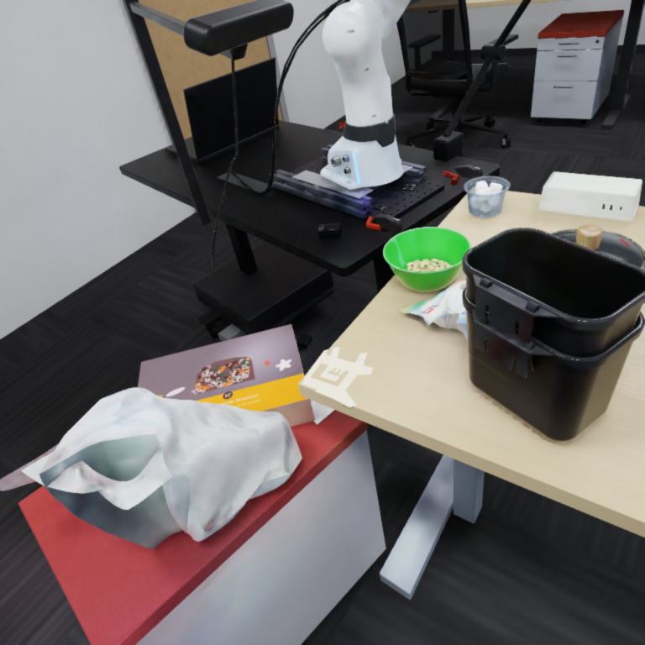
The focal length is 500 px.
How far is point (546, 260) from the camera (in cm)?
65.4
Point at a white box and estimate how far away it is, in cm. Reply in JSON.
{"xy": [613, 194], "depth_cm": 99.7}
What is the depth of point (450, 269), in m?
0.874
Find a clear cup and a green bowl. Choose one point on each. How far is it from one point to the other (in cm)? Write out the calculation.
Clear cup: at (488, 210), depth ≈ 109.5 cm
Green bowl: at (408, 243), depth ≈ 99.4 cm
Difference in the image plane ≈ 21.0 cm
Depth difference = 109.5 − 99.4 = 10.1 cm
Straight-line distance = √(difference in the image plane² + depth difference²) = √(21.0² + 10.1²) = 23.3 cm
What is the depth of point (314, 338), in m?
2.098
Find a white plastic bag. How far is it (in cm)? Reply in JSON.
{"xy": [187, 469], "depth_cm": 68.7}
